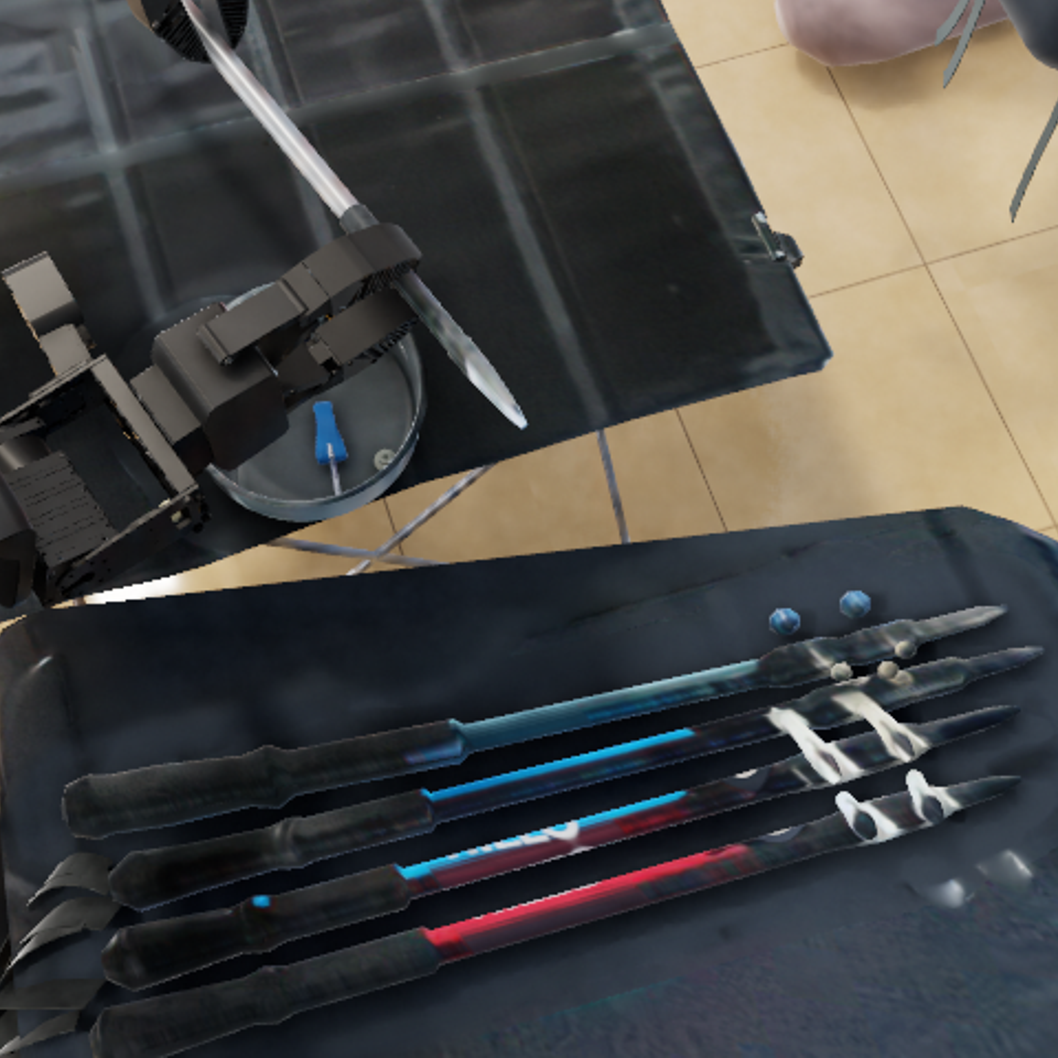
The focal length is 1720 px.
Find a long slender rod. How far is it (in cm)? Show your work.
Location: (309, 979)
Edge pixels: (90, 1045), (1009, 775)
Size in the image = √((1009 - 90)² + (1045 - 775)²) = 958 px
True size ≈ 58.0 cm
Depth = focal length × true size / size in the image = 1720 × 58.0 / 958 = 104.1 cm
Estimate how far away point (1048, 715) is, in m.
1.116
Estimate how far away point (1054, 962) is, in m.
1.048
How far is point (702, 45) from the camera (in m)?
1.901
